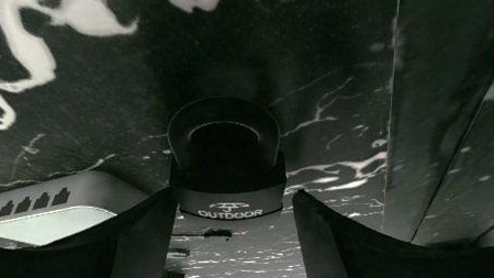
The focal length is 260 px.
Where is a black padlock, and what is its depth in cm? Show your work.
Location: (233, 198)
Opposite edges: (171, 164), (285, 161)
Size in pixels = √((285 − 171)² + (164 − 161)²) = 114 px
True size ≈ 5.2 cm
Distance = focal length × true size ÷ size in pixels = 260 × 5.2 ÷ 114 = 11.9 cm
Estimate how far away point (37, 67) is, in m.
0.09
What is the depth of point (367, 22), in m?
0.07
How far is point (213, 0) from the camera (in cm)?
6.9
